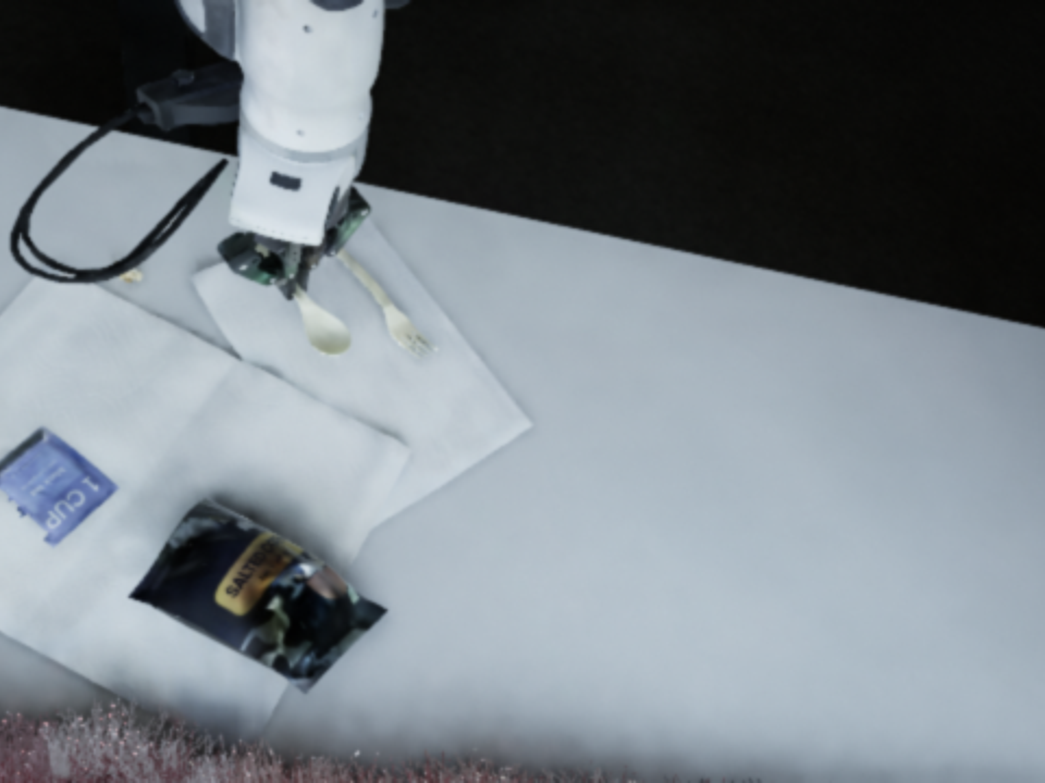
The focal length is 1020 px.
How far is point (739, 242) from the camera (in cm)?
225.0
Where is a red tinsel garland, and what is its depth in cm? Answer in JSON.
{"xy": [107, 760], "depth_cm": 69.8}
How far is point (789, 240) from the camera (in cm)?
229.4
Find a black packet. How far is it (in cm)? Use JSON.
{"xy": [238, 560], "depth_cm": 75.1}
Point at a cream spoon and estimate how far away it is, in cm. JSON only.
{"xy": [329, 331], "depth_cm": 88.6}
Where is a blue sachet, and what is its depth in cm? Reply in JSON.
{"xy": [57, 483], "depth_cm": 79.4}
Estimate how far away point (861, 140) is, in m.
2.514
